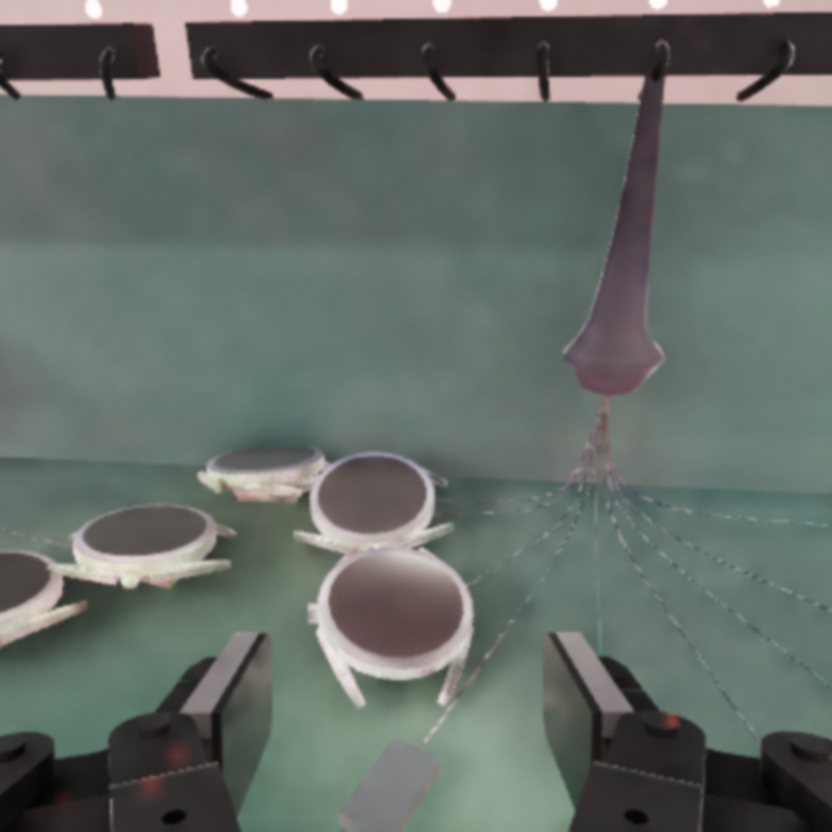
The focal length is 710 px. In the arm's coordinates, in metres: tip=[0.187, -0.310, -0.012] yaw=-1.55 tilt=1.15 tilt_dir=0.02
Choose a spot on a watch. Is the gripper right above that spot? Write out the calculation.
Watch: at (367, 589)
Where the gripper would land: (409, 825)
Offset right in the picture ≈ -0.012 m
Offset up in the picture ≈ 0.062 m
Picture right, in the arm's axes = (cos(yaw), sin(yaw)) = (cos(-1.55), sin(-1.55)) = (0.021, -1.000)
Picture up, in the arm's axes = (-sin(yaw), cos(yaw)) = (1.000, 0.021)
Move = offset right × picture right + offset up × picture up = -0.012 × (0.021, -1.000) + 0.062 × (1.000, 0.021) = (0.062, 0.013) m
Goal = tip + move = (0.187, -0.310) + (0.062, 0.013) = (0.249, -0.297) m
Length of the move = √(0.062² + 0.013²) = 0.063 m
Lined up (within 0.02 m)? 0.063 ≥ 0.02, so no
